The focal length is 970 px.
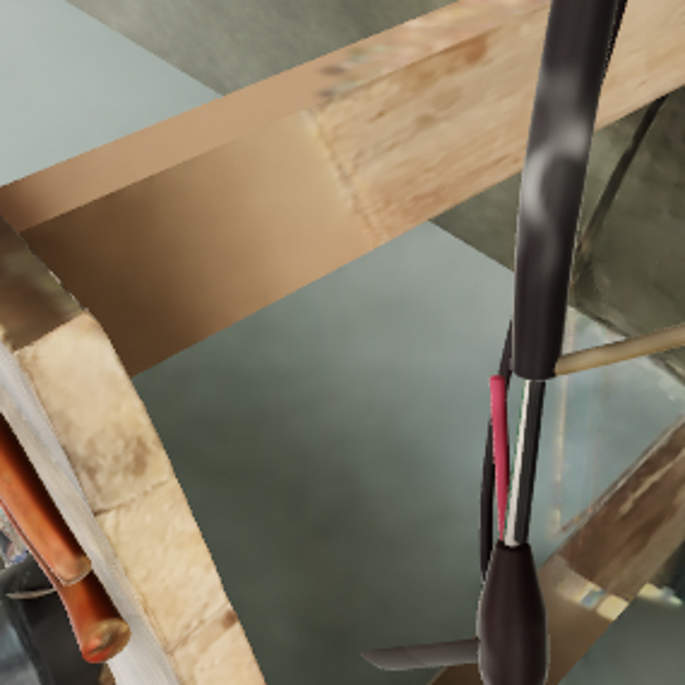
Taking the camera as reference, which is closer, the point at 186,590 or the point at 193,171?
the point at 186,590

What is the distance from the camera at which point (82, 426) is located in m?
0.25

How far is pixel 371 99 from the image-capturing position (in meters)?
0.41

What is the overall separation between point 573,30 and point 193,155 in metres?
0.28

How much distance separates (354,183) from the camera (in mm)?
426

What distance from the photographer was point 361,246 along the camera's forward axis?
45.0cm

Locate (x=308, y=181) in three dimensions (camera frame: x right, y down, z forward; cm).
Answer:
(-1.4, -6.9, 40.9)

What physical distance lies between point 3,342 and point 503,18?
0.29 m

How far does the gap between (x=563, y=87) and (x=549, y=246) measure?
0.060ft

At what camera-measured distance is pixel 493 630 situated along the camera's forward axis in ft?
0.44

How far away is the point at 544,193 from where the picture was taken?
11.1 centimetres

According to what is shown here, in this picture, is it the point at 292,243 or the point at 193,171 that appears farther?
the point at 292,243

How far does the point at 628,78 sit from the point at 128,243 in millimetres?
296

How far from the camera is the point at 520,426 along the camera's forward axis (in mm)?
124

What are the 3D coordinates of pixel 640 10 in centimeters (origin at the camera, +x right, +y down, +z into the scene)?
(15.5, -17.3, 49.0)

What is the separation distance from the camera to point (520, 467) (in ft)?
0.41
